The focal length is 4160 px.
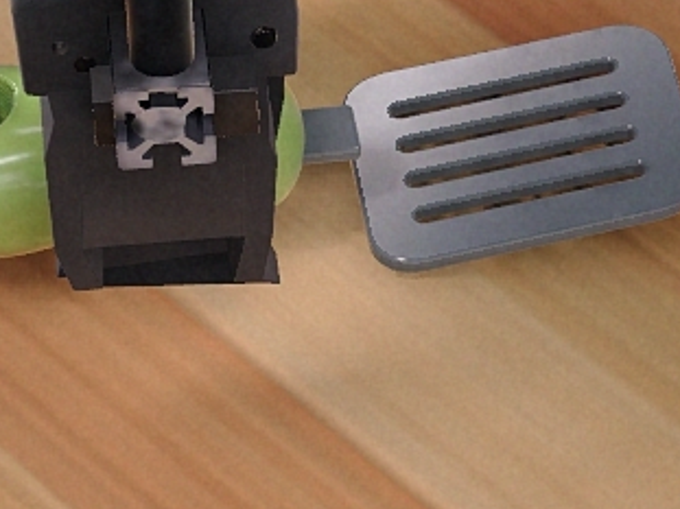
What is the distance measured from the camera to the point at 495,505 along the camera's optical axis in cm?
46.4

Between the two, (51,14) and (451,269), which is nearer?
(51,14)

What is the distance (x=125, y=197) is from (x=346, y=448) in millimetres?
47

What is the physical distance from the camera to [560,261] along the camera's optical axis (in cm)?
49.2

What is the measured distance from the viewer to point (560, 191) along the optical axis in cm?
50.1

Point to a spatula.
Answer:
(552, 60)

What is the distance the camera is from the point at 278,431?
47.3 cm

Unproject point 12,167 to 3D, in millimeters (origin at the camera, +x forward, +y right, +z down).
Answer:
(478, -38, -10)

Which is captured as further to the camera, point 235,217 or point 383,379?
point 383,379

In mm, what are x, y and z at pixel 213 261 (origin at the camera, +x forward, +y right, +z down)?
(461, -14, 1)

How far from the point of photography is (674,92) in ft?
1.643

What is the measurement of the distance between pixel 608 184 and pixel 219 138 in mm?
73

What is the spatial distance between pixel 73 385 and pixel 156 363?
1.0 centimetres

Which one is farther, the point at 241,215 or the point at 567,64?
the point at 567,64

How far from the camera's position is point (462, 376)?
47.9 cm

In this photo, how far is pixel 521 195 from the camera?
0.495 meters

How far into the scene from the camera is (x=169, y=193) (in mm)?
442

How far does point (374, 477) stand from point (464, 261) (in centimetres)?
3.4
